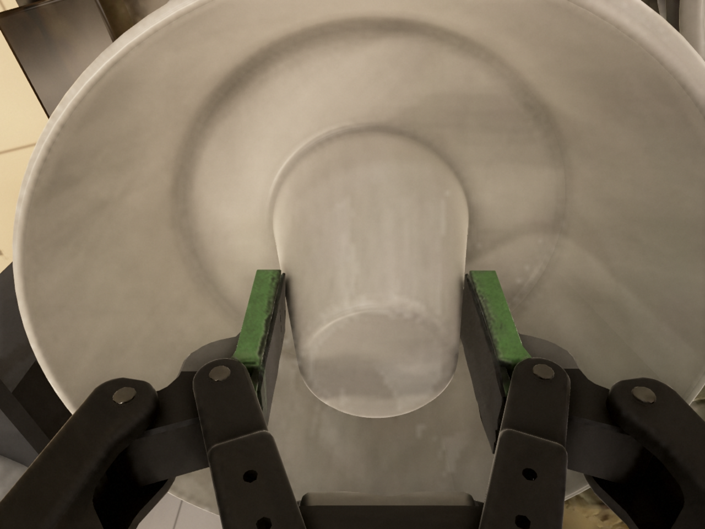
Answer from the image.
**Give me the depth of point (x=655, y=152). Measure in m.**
The depth is 0.128 metres.

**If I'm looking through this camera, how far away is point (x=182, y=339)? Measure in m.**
Approximately 0.189 metres.

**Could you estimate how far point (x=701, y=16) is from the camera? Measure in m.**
Approximately 0.228 metres.

